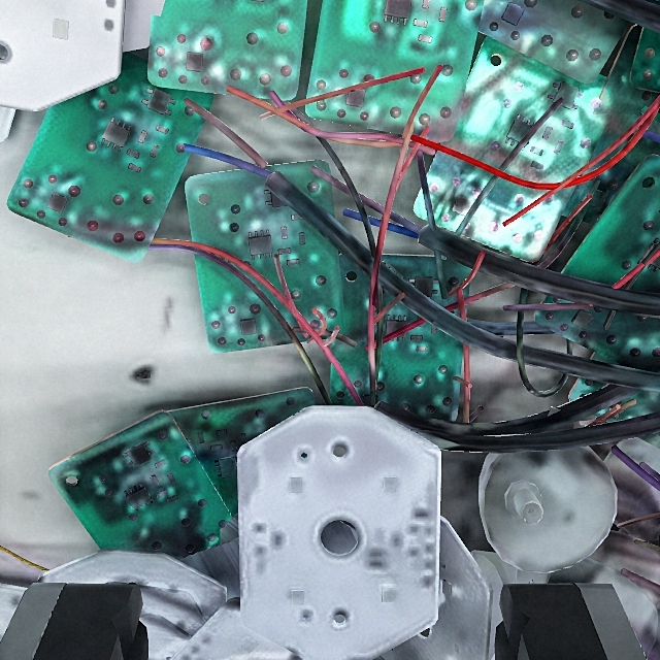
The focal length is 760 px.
Prompt: How far away does the flat plate at x=393, y=488 sit from the point where this was shot? Roughly is fine.
Response: 17 centimetres

Prompt: How far away does the green circuit board at x=653, y=254 sit from the point where this was shot? Roughly is fine.
Response: 15 centimetres

Prompt: How far away does point x=13, y=35 sit from the point where this was shot? Roughly is fine.
Response: 15 centimetres

Prompt: How far away does point x=289, y=189 sit from the point where this was shot? Roughly is fine.
Response: 16 centimetres

Prompt: How far away does point x=104, y=249 sit from the point where this was shot? Roughly is fine.
Response: 16 centimetres

